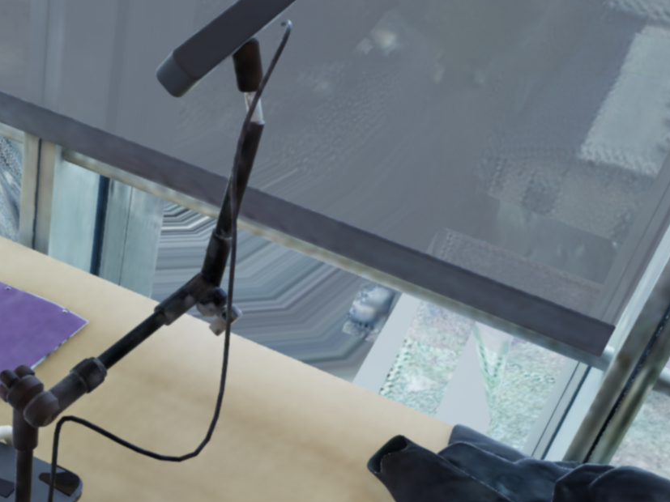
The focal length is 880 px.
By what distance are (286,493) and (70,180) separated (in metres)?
0.725

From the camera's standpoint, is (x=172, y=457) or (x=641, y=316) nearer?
(x=172, y=457)

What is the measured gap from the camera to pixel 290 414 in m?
1.313

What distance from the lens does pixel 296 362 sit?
1430mm

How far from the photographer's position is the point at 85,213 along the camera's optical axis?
1.660m

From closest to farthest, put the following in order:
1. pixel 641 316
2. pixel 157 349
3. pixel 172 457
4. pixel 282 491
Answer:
pixel 172 457 → pixel 282 491 → pixel 641 316 → pixel 157 349

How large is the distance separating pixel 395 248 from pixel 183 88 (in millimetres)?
667

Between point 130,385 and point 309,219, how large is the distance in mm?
369

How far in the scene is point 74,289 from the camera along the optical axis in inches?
57.19

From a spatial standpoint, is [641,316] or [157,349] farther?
[157,349]

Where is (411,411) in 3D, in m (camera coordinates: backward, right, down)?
(-1.392, 0.120, 0.255)

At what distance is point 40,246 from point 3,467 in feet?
2.259

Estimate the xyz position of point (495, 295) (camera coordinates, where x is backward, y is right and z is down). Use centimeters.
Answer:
(-130.6, 23.5, 6.7)

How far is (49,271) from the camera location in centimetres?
147.8

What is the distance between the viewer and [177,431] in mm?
1221

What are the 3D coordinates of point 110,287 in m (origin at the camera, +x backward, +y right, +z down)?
(-1.482, -0.383, 0.063)

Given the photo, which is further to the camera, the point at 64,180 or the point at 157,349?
the point at 64,180

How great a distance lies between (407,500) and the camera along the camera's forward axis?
1.143 m

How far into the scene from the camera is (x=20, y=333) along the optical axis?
1.299m

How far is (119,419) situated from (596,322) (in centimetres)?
69.1

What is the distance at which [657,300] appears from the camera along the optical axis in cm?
125.4

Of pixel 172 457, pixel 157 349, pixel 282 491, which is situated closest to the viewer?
pixel 172 457

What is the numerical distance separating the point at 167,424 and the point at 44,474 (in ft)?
0.924
